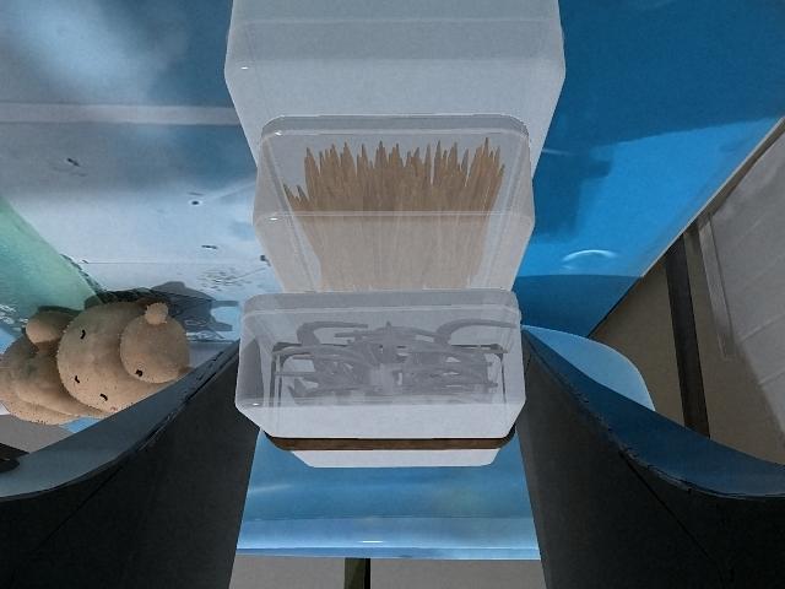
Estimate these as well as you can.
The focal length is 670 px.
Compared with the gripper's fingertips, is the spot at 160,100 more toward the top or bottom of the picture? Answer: top
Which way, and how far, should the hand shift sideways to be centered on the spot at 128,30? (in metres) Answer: 0.055 to the left
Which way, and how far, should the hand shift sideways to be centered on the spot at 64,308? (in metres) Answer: 0.145 to the left
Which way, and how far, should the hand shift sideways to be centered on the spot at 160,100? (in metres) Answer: 0.056 to the left
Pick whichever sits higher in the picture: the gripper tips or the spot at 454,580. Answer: the gripper tips
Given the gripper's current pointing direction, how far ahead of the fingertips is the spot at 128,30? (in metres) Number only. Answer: 0.049
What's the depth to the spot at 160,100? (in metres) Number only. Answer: 0.164
